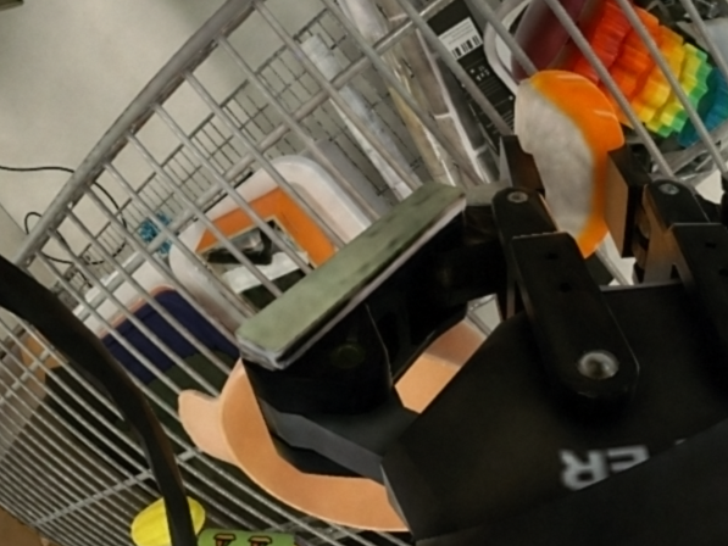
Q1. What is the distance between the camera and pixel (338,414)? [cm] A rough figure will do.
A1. 9

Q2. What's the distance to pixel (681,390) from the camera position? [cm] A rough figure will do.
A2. 7

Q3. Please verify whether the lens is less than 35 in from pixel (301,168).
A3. yep

